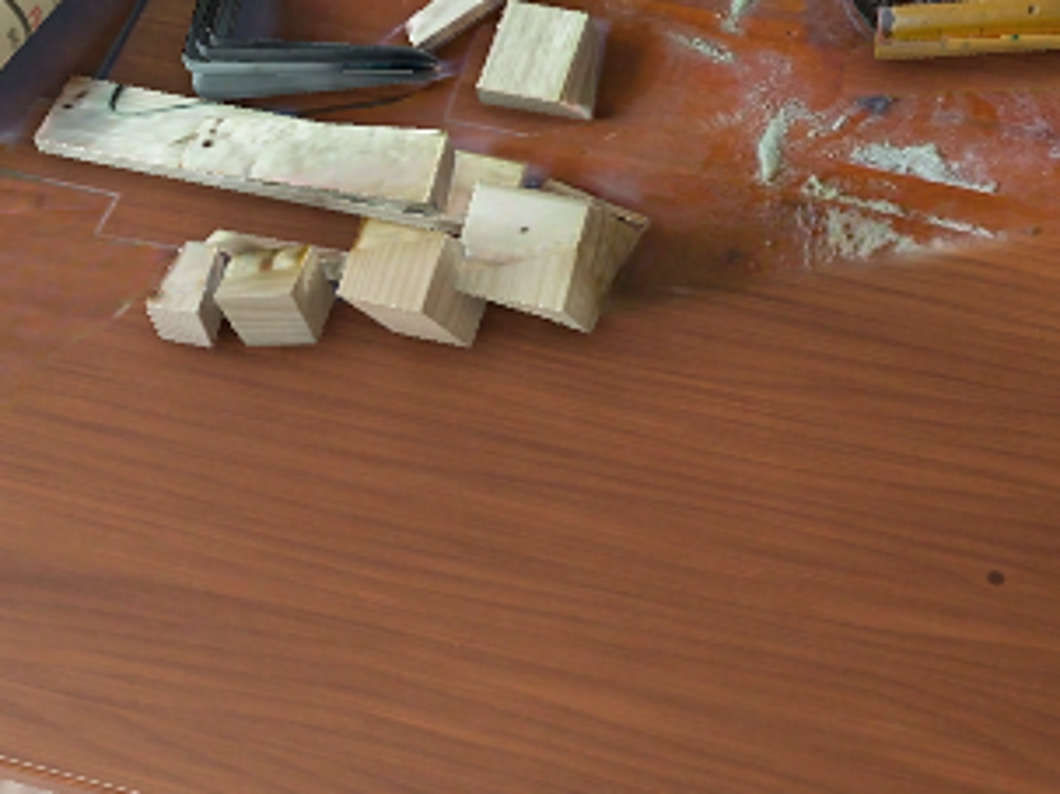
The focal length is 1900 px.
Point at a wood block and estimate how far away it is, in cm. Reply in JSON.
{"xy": [578, 239], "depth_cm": 91.7}
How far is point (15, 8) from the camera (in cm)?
100.1
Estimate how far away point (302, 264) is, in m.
0.907
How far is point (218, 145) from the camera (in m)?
0.964
